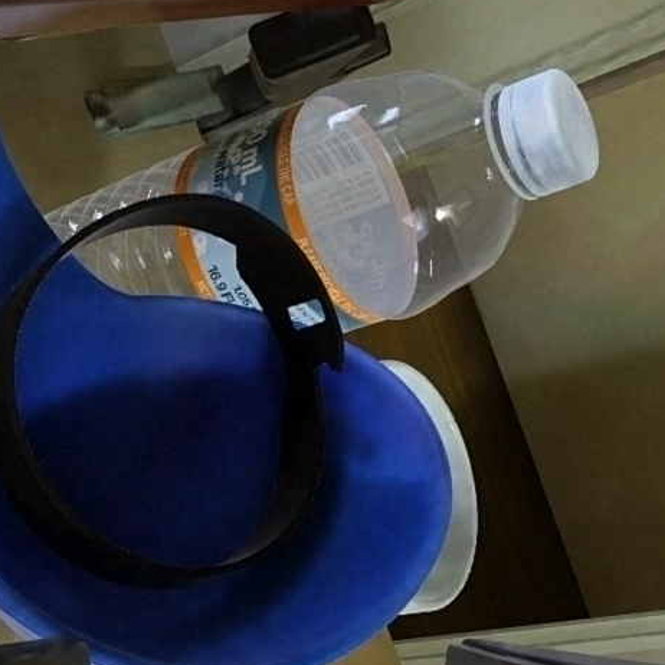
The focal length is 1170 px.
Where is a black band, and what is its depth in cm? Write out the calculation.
Pixel: (265, 259)
Edges: (115, 584), (196, 193)
Size in pixels = sqrt((196 - 115)^2 + (584 - 193)^2) = 399 px
Physical size: about 6.3 cm
Distance from the camera = focal length * physical size / size in pixels = 1170 * 6.3 / 399 = 18.5 cm
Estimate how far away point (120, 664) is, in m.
0.140
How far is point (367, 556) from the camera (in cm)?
18.2
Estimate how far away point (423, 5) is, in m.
1.683
